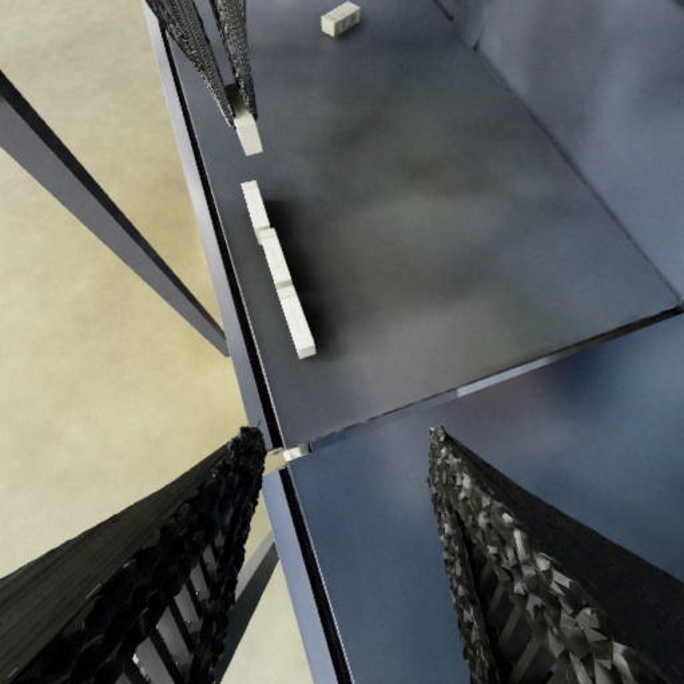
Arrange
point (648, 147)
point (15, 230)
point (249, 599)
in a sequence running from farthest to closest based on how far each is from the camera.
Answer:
point (15, 230), point (249, 599), point (648, 147)

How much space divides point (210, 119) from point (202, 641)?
33.2cm

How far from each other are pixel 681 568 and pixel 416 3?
1.763 ft

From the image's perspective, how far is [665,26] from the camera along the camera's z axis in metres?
0.182

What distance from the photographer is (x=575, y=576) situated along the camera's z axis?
3.9 centimetres

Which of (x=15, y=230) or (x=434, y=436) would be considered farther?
(x=15, y=230)

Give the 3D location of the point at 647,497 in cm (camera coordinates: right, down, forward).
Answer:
(16.9, 8.6, 16.6)

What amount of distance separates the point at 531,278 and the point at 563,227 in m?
0.058

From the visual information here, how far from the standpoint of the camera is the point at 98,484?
36.51 inches

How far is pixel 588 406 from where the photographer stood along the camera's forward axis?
0.183 metres

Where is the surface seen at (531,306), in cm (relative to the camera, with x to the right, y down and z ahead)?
(13.0, -2.4, 20.6)

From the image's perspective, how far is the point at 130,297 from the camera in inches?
45.41

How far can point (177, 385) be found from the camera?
1042 millimetres

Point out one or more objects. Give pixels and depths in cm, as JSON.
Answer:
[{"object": "white eraser", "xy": [270, 245], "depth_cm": 19.5}]

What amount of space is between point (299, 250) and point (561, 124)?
251 millimetres

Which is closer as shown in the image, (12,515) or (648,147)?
(648,147)

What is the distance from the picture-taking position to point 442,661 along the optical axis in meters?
0.138

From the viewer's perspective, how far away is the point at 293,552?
160 mm
